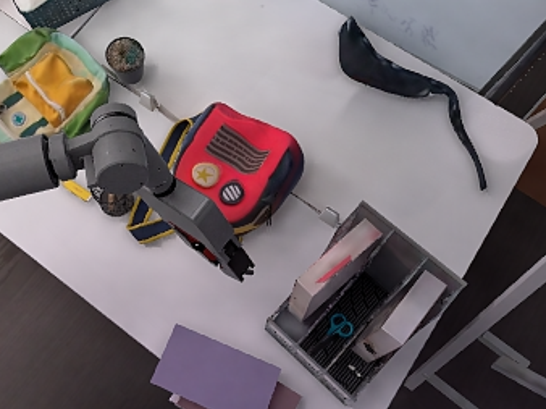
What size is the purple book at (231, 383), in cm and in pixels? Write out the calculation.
Actual size ~ 23.9 cm
Endpoints: (163, 354), (269, 399)
Apparent size = sqrt((269 - 163)**2 + (399 - 354)**2) = 115 px
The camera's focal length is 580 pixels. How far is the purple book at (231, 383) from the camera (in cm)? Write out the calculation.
Distance from the camera = focal length * actual size / apparent size = 580 * 23.9 / 115 = 120.5 cm
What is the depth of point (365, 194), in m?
1.423
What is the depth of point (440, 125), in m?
1.491
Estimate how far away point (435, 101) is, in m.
1.520
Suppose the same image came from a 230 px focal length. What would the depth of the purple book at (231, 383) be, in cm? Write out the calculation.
Distance from the camera = focal length * actual size / apparent size = 230 * 23.9 / 115 = 47.8 cm
